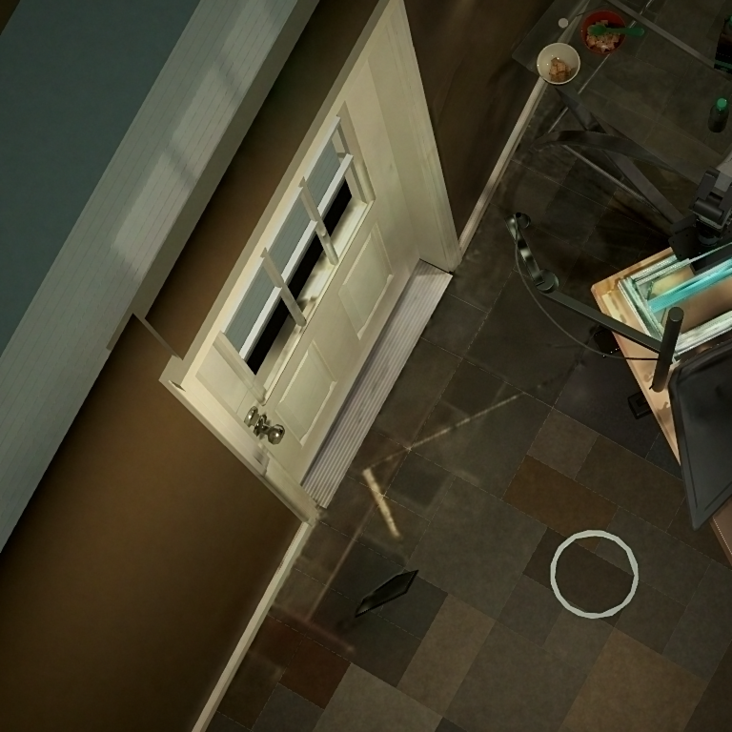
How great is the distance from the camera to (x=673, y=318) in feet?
13.318

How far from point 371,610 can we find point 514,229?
4.833ft

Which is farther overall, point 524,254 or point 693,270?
point 693,270

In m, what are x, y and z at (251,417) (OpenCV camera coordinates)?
(-0.281, 0.127, 4.583)

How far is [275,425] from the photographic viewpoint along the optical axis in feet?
15.495

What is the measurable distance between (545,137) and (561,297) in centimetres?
120.0

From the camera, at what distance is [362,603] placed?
5.458m

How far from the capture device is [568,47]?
494.4 cm

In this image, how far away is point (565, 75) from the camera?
497.7 cm

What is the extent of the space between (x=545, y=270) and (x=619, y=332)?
0.227 m

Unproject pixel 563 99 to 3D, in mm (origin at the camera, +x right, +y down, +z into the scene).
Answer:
(549, -740, 5205)

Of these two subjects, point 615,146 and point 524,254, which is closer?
point 524,254

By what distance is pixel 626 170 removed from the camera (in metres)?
5.423

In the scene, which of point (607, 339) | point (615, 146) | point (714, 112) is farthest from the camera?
point (607, 339)

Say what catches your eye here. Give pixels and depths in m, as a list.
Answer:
- red bowl (619, 24): 4.983 m

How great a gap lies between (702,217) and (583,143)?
0.712 metres

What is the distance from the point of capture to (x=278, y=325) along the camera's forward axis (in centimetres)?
570.7

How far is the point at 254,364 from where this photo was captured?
223.95 inches
